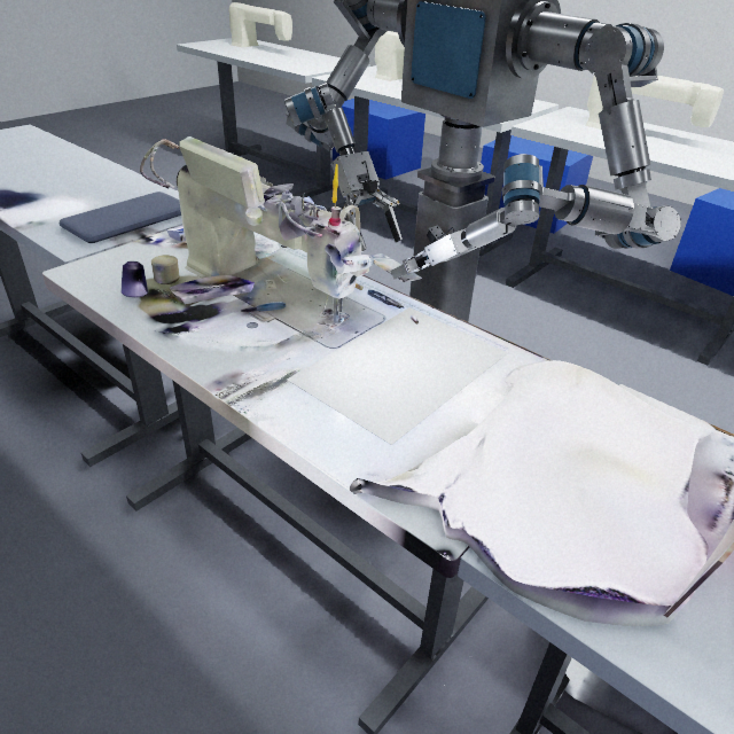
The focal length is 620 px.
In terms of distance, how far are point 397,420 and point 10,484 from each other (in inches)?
57.29

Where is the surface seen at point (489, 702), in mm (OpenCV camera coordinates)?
(286, 785, 1441)

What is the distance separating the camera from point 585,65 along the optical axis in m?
1.224

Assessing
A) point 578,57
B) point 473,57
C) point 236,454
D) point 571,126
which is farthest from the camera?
point 571,126

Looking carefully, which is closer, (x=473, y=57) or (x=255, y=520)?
(x=473, y=57)

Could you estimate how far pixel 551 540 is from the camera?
0.835 metres

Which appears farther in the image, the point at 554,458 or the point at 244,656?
the point at 244,656

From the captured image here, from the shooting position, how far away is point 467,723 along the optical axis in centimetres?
140.2

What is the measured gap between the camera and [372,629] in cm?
157.8

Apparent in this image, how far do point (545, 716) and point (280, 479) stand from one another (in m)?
1.010

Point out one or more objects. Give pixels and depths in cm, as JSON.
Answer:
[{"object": "dark blue-grey slab", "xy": [116, 215], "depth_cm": 171.2}, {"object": "sewing machine", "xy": [227, 233], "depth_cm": 144.2}]

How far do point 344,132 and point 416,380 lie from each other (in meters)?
0.590

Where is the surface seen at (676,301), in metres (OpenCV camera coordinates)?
(1.412, -0.301, 2.814)

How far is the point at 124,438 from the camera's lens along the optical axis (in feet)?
6.739

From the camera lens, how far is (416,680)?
1.444 meters

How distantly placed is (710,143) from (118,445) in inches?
103.76

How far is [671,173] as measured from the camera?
2361mm

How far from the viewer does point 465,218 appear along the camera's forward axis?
1611mm
